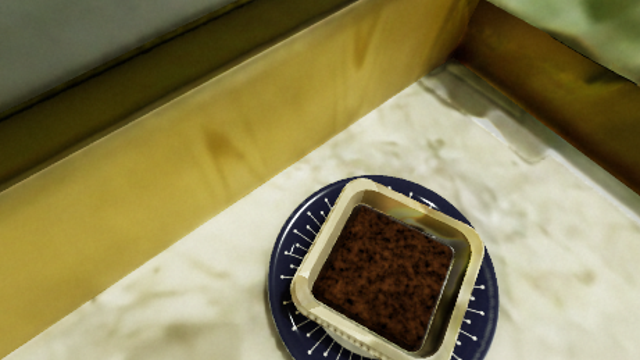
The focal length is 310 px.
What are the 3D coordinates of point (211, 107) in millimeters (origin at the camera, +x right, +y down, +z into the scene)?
(-56, -36, 158)

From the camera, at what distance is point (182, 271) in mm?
215

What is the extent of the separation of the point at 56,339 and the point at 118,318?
40mm

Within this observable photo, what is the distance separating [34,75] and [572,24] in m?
0.302

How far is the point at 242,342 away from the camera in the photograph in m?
0.194

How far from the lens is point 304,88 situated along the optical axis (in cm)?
19.8

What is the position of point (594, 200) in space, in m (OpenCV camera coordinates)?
(0.219, 0.018, 0.248)

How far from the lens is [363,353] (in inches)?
7.35

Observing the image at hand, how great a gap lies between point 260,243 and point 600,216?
0.266 m

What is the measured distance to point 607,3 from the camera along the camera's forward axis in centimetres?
19.9

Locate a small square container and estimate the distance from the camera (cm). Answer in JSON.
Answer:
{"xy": [379, 245], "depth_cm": 18.8}

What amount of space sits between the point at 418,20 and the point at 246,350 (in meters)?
0.258

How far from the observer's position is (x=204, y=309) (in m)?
0.203

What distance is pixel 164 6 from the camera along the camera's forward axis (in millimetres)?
145

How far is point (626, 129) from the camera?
0.237 m

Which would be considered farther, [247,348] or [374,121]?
[374,121]

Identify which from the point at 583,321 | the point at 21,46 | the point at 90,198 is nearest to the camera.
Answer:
the point at 21,46

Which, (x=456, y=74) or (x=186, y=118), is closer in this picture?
(x=186, y=118)
